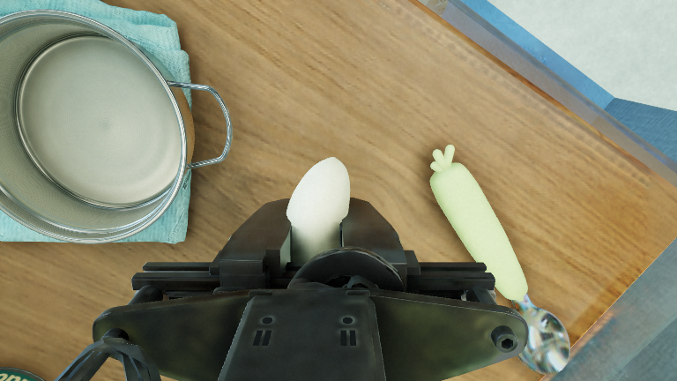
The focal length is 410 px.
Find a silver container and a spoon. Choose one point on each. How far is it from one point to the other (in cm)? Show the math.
Silver container: pixel (100, 92), depth ≈ 19.6 cm
Spoon: pixel (455, 195), depth ≈ 20.2 cm
Gap across the image ≈ 17.9 cm
Depth gap = 20.2 − 19.6 = 0.6 cm
Distance = √(gap across the image² + depth gap²) = √(17.9² + 0.6²) = 17.9 cm
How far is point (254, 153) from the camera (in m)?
0.213
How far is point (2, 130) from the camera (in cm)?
19.2
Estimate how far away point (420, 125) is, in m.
0.209
